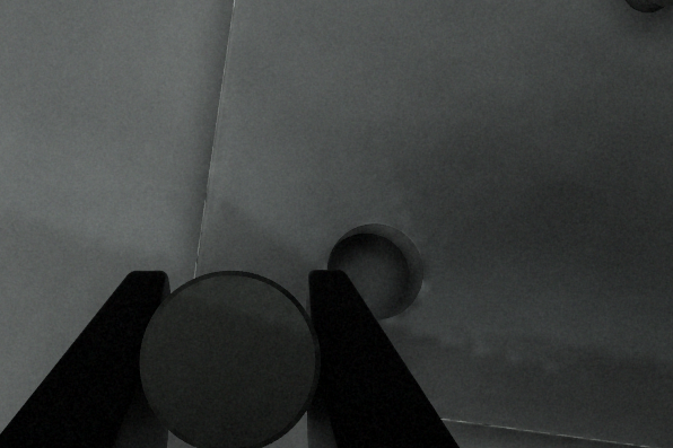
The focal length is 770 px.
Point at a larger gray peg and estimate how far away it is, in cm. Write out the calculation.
Location: (243, 368)
Endpoints: (140, 362), (320, 362)
Size in the image = 320 − 140 = 180 px
Actual size ≈ 1.6 cm
Depth = focal length × actual size ÷ size in the image = 770 × 1.6 ÷ 180 = 6.8 cm
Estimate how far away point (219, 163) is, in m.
0.138
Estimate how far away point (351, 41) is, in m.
0.141
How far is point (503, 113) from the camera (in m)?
0.139
